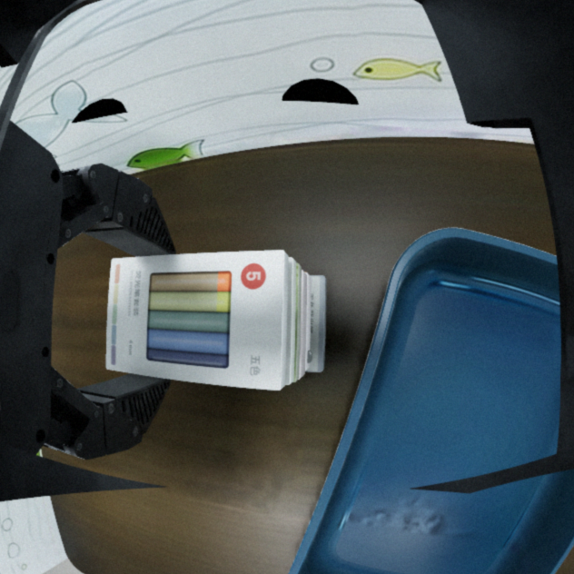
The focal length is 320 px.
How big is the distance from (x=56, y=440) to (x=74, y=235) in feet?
0.241

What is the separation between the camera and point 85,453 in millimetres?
95

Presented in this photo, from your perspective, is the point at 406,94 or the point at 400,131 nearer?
the point at 406,94

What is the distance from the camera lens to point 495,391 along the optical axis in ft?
0.762

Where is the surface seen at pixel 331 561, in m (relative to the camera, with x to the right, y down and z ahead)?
(0.048, 0.271, 0.238)

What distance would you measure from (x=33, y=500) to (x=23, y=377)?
19.28 inches

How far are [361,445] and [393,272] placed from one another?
0.152 metres

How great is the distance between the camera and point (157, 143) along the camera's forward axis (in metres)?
0.285

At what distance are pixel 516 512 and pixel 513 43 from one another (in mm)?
372

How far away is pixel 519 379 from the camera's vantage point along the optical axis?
22.8 cm

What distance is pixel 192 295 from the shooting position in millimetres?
179

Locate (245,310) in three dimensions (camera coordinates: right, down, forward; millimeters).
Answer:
(-22, 12, 172)

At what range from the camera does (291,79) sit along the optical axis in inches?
8.30

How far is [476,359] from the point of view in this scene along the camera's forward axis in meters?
0.240

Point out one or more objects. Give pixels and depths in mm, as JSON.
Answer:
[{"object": "white highlighter set box", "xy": [165, 309], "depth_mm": 181}]

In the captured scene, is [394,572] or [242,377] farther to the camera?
[394,572]

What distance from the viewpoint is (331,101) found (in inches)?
0.84
